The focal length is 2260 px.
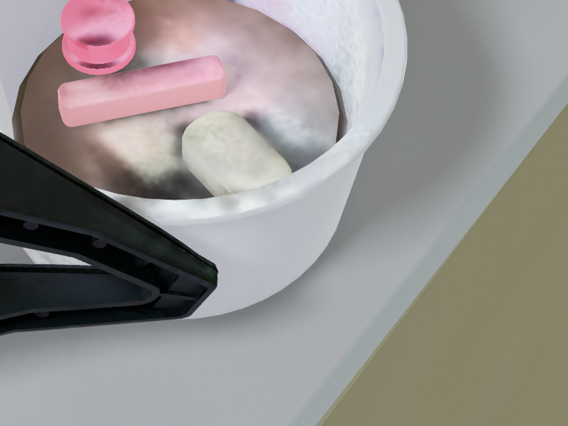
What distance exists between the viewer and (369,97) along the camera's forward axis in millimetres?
467

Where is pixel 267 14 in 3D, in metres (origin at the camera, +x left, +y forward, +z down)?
(0.004, 0.505, -0.044)

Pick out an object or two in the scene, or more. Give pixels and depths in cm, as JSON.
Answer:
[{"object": "pink bar", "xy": [173, 90], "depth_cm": 47.8}, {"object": "pink spool", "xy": [100, 48], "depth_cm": 48.0}]

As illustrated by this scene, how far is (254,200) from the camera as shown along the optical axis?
43.6 cm

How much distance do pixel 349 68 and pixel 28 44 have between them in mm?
71

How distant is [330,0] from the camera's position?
488 millimetres

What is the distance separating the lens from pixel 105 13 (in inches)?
19.10

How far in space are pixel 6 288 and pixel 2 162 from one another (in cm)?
4.3

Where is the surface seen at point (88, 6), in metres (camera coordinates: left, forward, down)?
(0.042, 0.486, -0.044)

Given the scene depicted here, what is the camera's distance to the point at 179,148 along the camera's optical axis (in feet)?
1.563

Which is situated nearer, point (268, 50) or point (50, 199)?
point (50, 199)

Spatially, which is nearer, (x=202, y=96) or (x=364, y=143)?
(x=364, y=143)

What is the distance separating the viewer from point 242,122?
47.2 cm

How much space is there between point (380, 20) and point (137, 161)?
0.059 meters

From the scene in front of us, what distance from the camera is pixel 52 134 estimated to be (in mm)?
477

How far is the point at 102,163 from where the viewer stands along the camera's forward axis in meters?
0.473

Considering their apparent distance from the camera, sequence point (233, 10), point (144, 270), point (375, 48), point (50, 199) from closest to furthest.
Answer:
point (50, 199), point (144, 270), point (375, 48), point (233, 10)

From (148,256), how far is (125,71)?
0.067 m
